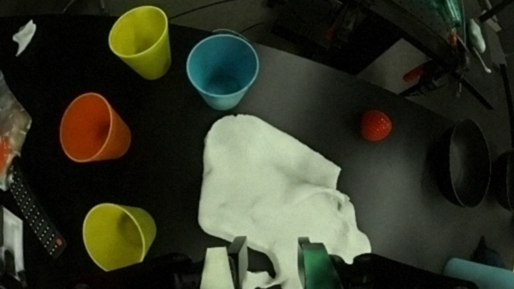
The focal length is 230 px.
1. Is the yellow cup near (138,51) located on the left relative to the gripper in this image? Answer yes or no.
yes
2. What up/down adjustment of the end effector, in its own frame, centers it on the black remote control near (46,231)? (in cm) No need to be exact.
6 cm down
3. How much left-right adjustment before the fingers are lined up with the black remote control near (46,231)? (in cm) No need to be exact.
34 cm left
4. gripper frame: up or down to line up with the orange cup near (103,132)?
up
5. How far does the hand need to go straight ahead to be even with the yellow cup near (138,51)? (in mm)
roughly 123 mm
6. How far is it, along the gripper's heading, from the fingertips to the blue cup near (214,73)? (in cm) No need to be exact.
roughly 15 cm
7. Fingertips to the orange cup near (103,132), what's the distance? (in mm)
roughly 291 mm
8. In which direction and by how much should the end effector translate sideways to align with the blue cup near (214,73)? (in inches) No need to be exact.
3 in left
